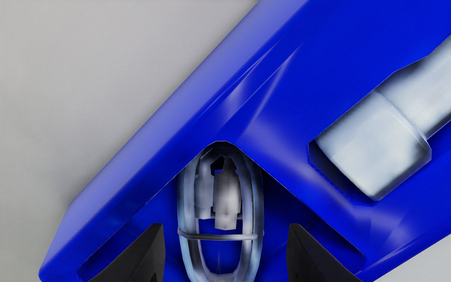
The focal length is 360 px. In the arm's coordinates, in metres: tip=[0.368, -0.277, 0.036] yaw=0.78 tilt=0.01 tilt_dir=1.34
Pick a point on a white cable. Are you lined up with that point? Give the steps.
White cable: pixel (201, 184)
Spot straight below the gripper: (225, 216)
Error right in the image ≈ -0.007 m
Error up in the image ≈ 0.016 m
Image right, in the arm's axes = (cos(yaw), sin(yaw)) = (cos(0.78), sin(0.78)) = (0.711, 0.703)
Image up, in the arm's axes = (-sin(yaw), cos(yaw)) = (-0.703, 0.711)
Move = error right × image right + error up × image up = -0.007 × (0.711, 0.703) + 0.016 × (-0.703, 0.711) = (-0.016, 0.006) m
Goal = tip + move = (0.368, -0.277) + (-0.016, 0.006) = (0.352, -0.271) m
Distance to move = √((-0.016)² + 0.006²) = 0.017 m
Lined up (within 0.02 m)? 0.017 < 0.02, so yes
